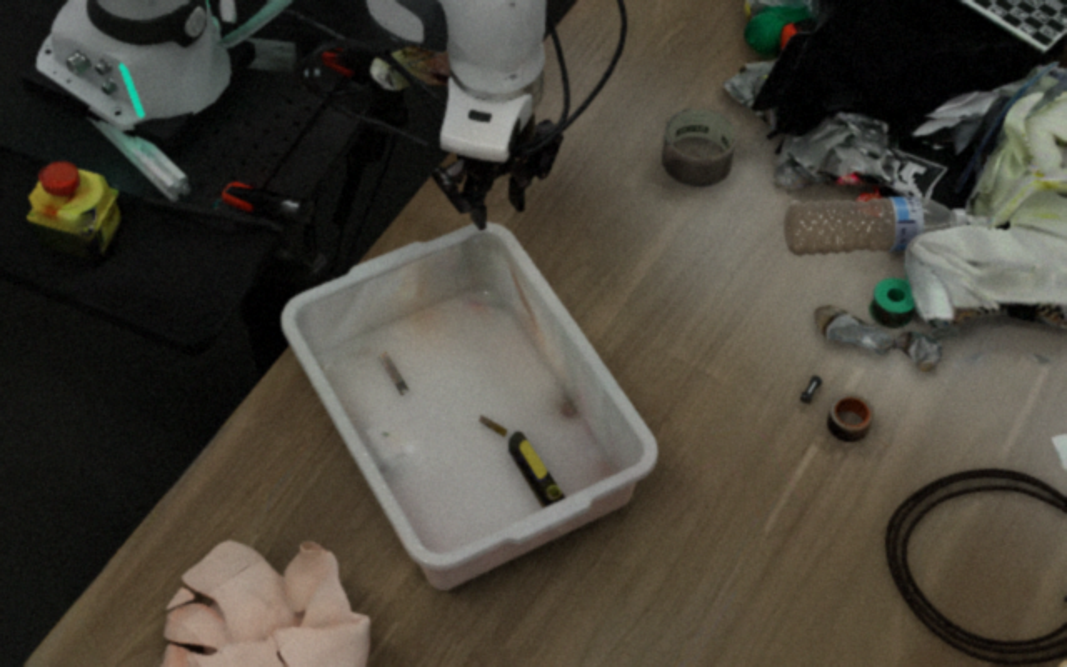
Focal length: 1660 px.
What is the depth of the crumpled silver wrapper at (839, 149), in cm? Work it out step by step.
Physical size ≈ 12.3 cm
Edge pixels: (780, 152), (886, 147)
Size in pixels = √((886 − 780)² + (152 − 147)²) = 106 px
Distance = focal length × physical size / size in pixels = 1660 × 12.3 / 106 = 192.6 cm
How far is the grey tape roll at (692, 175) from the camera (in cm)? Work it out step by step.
Physical size ≈ 9.6 cm
Edge pixels: (694, 186), (703, 108)
Size in pixels = √((703 − 694)² + (186 − 108)²) = 79 px
Distance = focal length × physical size / size in pixels = 1660 × 9.6 / 79 = 201.7 cm
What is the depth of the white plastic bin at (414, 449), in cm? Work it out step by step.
Physical size ≈ 27.0 cm
Edge pixels: (354, 460), (581, 332)
Size in pixels = √((581 − 354)² + (460 − 332)²) = 261 px
Distance = focal length × physical size / size in pixels = 1660 × 27.0 / 261 = 171.7 cm
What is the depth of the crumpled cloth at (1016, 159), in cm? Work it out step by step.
Physical size ≈ 12.9 cm
Edge pixels: (1016, 102), (1016, 213)
Size in pixels = 213 − 102 = 111 px
Distance = focal length × physical size / size in pixels = 1660 × 12.9 / 111 = 192.9 cm
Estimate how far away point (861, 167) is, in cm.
190.6
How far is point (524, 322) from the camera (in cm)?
179.8
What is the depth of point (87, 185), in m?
1.779
